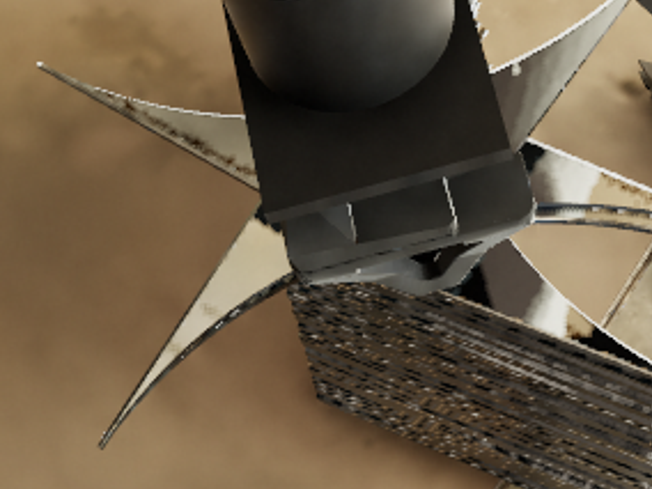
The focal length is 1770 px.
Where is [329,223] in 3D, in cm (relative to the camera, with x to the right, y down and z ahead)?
(0.1, -0.5, 46.6)

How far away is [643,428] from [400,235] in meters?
0.145

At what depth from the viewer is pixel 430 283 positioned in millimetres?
534

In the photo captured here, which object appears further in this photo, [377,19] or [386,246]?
[386,246]

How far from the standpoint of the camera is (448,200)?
468 mm

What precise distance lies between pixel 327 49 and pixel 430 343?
0.615 ft

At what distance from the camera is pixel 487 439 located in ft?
2.129

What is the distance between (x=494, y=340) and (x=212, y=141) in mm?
112

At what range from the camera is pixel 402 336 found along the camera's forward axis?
0.603 m

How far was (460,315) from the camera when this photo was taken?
567mm

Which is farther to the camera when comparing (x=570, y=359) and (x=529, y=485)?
(x=529, y=485)

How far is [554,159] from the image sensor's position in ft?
1.882

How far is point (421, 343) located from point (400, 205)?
13.9 cm

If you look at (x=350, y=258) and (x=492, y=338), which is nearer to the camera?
(x=350, y=258)

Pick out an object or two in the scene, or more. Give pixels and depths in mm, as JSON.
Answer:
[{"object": "curved mirror offcut", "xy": [246, 265], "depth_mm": 568}]

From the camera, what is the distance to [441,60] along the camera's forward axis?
461 millimetres

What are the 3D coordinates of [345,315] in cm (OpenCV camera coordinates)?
(0.7, 2.5, 61.0)

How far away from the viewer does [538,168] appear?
573 millimetres
